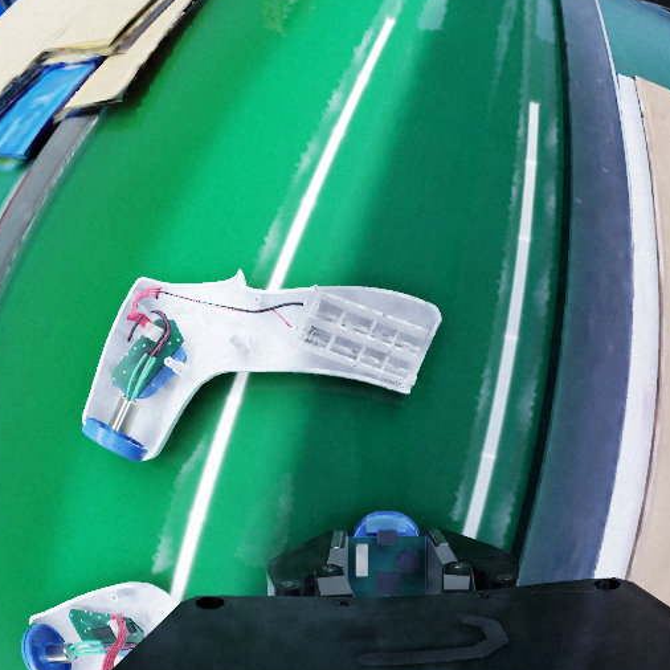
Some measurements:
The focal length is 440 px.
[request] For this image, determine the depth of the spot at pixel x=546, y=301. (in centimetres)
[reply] About 19.7 centimetres.
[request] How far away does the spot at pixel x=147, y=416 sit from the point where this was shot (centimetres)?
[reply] About 18.7 centimetres.
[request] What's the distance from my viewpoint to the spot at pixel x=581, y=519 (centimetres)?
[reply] About 15.1 centimetres.
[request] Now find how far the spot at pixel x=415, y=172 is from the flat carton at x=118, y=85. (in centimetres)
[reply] About 21.6 centimetres.
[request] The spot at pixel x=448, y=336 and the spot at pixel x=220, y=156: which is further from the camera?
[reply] The spot at pixel x=220, y=156.
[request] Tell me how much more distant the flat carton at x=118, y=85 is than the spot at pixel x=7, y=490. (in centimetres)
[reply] About 6.8 centimetres.
